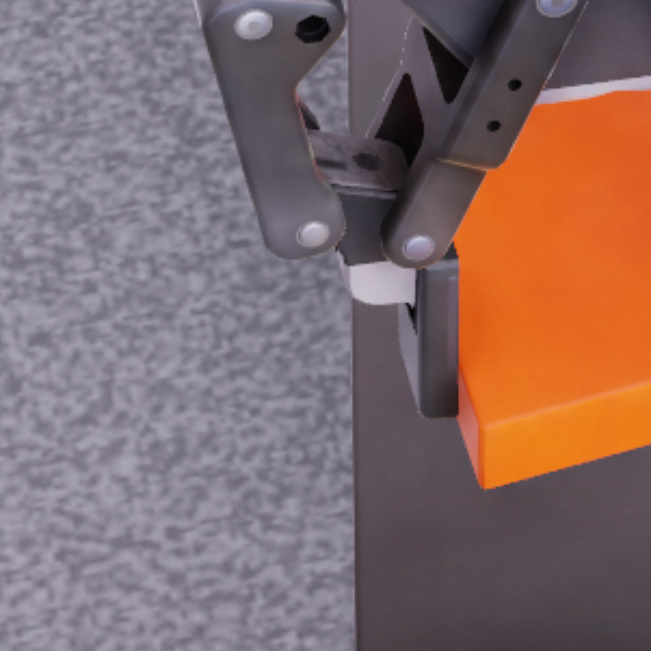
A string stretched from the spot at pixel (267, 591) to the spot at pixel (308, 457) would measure 6 cm.
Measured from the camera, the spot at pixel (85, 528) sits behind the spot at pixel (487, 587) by 102 cm.
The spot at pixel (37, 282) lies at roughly 214 cm from the camera.
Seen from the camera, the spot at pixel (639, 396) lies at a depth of 97 cm.
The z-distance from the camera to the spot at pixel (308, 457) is 208 cm.
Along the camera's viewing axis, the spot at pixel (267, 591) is 204 cm out.
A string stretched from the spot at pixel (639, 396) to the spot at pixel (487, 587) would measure 9 cm.
